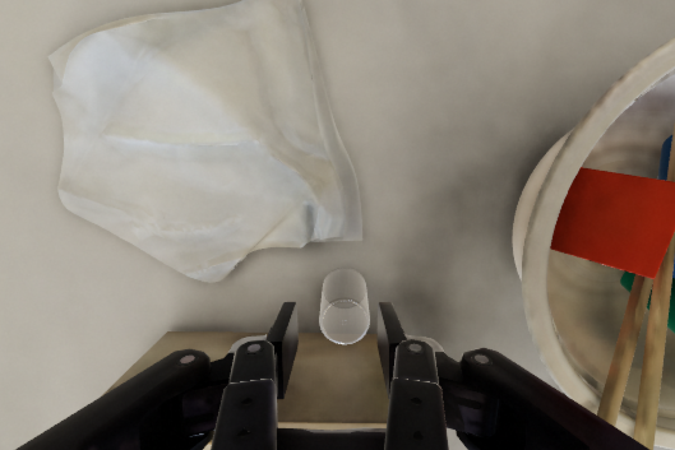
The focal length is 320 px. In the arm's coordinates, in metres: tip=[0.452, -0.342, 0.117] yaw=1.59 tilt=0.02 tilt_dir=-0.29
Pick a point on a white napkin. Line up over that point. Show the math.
White napkin: at (180, 152)
Going straight down, the gripper lands at: (338, 297)
Error right in the image: about -0.073 m
Error up in the image: about 0.074 m
Image right, in the arm's axes = (cos(yaw), sin(yaw)) = (cos(1.59), sin(1.59)) = (-0.019, 1.000)
Image up, in the arm's axes = (-sin(yaw), cos(yaw)) = (-1.000, -0.019)
Move = error right * image right + error up * image up = -0.073 * (-0.019, 1.000) + 0.074 * (-1.000, -0.019) = (-0.073, -0.074) m
Target = tip + move = (0.452, -0.342) + (-0.073, -0.074) = (0.379, -0.416) m
Distance to move = sqrt((-0.073)^2 + (-0.074)^2) = 0.104 m
Lined up before the move (within 0.02 m)? 0.104 >= 0.02, so no
